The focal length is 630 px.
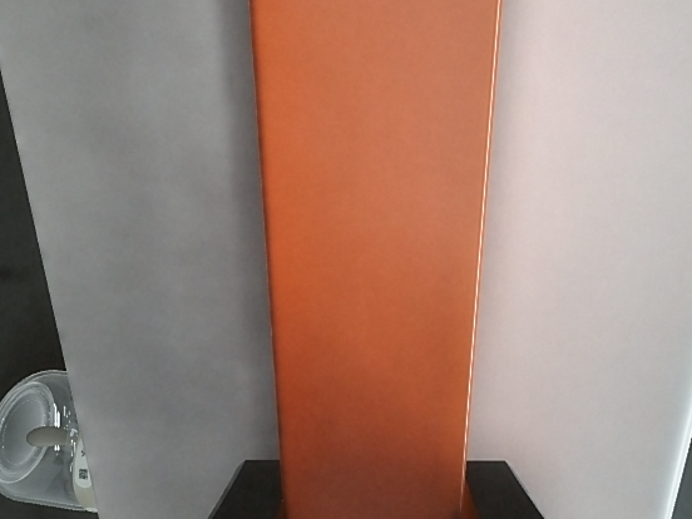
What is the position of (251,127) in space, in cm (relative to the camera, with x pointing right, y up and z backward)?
(-1.3, 1.8, -8.3)

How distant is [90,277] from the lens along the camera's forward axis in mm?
100

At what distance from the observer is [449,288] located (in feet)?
0.199

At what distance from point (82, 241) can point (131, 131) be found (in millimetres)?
21

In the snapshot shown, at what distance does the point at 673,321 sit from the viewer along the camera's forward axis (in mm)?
83

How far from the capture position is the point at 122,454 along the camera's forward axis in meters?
0.115

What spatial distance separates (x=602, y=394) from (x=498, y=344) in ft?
0.054

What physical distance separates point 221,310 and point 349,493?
3.7 cm

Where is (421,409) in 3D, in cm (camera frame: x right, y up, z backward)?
(0.8, -1.6, -6.7)

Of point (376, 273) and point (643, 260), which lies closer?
point (376, 273)

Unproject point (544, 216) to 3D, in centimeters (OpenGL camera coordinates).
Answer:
(2.6, 0.6, -8.1)

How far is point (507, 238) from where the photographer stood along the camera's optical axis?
83mm

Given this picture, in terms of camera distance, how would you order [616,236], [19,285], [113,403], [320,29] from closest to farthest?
1. [320,29]
2. [616,236]
3. [113,403]
4. [19,285]

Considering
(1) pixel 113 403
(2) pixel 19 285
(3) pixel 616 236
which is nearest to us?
(3) pixel 616 236

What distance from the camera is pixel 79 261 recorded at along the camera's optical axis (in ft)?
0.323

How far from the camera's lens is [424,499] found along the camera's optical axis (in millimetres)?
72

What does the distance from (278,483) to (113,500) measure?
60 millimetres

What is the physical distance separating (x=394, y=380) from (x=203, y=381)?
48mm

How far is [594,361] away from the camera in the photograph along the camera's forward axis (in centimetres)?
8.8

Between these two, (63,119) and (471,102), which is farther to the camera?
(63,119)

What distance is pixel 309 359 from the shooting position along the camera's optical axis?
2.51 inches

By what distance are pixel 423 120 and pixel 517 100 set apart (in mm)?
27
